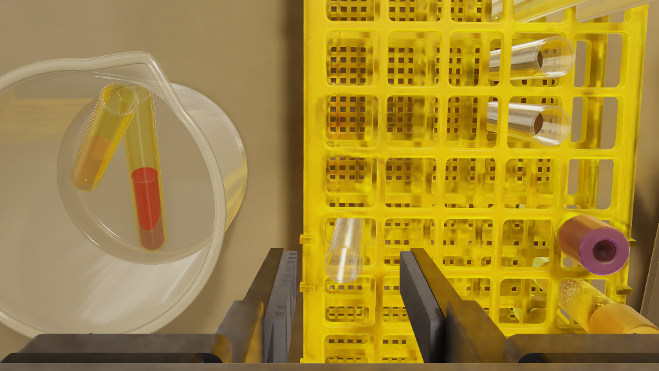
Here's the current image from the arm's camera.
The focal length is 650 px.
[request] For this photo, is the clear tube at (340, 268) or the spot at pixel (185, 2) closer to the camera?
[reply] The clear tube at (340, 268).
[request] How far off is the yellow tube rack at (584, 149) from whoever took this picture?
[reply] Approx. 21.4 cm.
[request] Estimate the distance that separates the clear tube at (340, 268) and the yellow tube rack at (584, 149).
[reply] Approx. 8.9 cm.
[request] Taking depth into account, what's the distance between the spot at pixel (185, 2) and the spot at pixel (503, 272)?
[reply] Approx. 16.5 cm.
[request] What depth does the camera see the spot at pixel (54, 338) at?
[reply] Approx. 8.1 cm.
[request] Depth reading at the spot at pixel (593, 84)?
[reply] Approx. 23.8 cm.
